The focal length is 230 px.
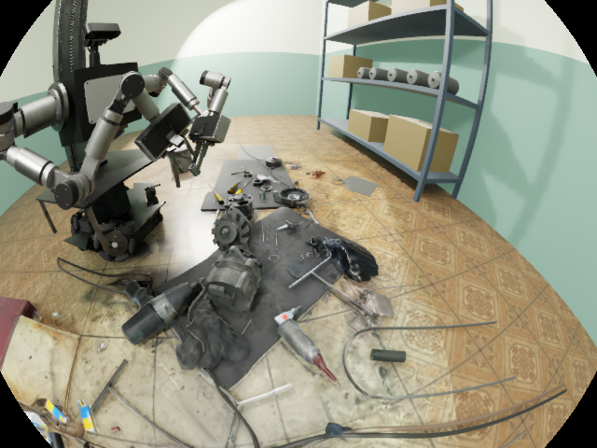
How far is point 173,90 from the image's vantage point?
77.7 centimetres

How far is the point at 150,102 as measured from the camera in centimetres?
42.8

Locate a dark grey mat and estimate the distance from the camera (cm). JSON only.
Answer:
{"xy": [291, 248], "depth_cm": 83.0}

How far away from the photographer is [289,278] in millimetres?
712

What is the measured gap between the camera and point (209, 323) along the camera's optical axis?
1.625 ft

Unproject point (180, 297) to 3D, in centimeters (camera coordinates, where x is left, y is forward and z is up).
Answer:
(31.6, 53.6, -19.6)

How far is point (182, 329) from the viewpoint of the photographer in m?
0.51

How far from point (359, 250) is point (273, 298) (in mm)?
336

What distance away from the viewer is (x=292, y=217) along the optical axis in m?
0.98

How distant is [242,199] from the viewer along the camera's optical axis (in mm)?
924

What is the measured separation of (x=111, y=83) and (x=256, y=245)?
0.79 m

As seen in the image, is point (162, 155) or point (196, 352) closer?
point (196, 352)

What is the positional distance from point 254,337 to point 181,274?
340 millimetres

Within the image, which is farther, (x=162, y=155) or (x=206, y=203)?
(x=206, y=203)

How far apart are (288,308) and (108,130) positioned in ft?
2.14

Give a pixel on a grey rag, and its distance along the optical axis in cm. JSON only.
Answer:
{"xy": [214, 345], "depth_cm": 47.2}

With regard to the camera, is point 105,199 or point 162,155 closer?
point 162,155

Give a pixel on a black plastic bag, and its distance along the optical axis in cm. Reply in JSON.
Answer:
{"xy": [367, 269], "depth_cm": 72.2}

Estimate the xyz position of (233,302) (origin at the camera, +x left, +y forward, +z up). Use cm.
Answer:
(17.1, 56.4, -20.8)

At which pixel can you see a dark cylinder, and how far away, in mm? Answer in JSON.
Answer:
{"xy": [378, 354], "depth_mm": 480}

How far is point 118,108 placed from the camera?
36.1 cm
